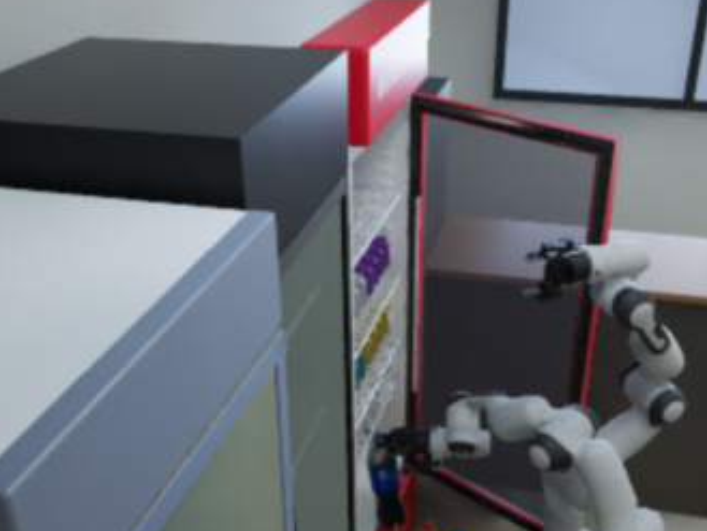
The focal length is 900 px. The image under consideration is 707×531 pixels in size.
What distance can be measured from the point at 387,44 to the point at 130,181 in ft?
2.935

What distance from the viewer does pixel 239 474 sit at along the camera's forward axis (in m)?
1.341

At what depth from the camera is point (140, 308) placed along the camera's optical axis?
109.7 cm

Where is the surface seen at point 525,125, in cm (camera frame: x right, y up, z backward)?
(44.9, 36.1, -239.5)

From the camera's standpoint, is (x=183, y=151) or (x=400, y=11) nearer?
(x=183, y=151)

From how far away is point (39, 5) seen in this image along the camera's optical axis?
2052 mm

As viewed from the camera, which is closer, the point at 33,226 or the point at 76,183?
the point at 33,226

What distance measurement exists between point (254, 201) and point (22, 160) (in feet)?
1.263

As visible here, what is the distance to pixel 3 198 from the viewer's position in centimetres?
144.2

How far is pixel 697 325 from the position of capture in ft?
10.428

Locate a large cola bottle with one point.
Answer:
[387, 489]

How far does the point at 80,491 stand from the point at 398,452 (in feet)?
6.077

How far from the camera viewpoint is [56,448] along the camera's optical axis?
84.9cm

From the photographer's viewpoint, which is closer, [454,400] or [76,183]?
[76,183]

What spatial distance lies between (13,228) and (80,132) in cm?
20.1

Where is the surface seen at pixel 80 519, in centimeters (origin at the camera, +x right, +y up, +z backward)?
(-27.6, -25.6, -89.9)

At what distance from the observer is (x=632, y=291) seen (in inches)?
85.74

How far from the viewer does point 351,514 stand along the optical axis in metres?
2.391
